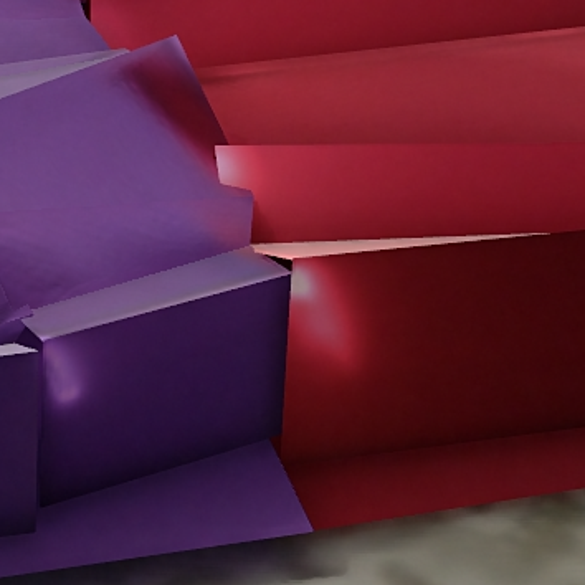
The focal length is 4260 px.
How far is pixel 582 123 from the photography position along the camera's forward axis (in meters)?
0.84

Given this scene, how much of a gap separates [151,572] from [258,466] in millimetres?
30

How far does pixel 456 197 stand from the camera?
79.8 centimetres

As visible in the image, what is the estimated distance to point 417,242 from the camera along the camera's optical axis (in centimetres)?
78.3

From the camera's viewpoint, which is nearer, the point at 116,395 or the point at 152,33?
the point at 116,395

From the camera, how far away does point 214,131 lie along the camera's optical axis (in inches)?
31.30

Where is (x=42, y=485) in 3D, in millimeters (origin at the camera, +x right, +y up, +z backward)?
(-44, -34, -749)

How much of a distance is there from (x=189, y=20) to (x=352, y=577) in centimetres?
14.8

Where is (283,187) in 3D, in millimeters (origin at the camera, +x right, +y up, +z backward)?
(-2, 19, -790)

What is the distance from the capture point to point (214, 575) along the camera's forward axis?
0.75 m

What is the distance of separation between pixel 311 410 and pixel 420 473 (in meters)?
0.02

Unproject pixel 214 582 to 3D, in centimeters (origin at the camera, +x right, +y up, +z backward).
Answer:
(-1.4, -5.1, -75.0)

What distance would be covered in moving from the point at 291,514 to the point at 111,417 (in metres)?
0.04

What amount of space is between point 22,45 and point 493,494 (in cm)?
14.1

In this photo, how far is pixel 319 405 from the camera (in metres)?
0.77

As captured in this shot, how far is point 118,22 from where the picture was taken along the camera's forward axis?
0.85 meters

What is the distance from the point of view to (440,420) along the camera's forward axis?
0.78 meters

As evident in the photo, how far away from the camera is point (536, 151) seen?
80.5 centimetres

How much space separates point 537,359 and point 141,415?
7.6 centimetres
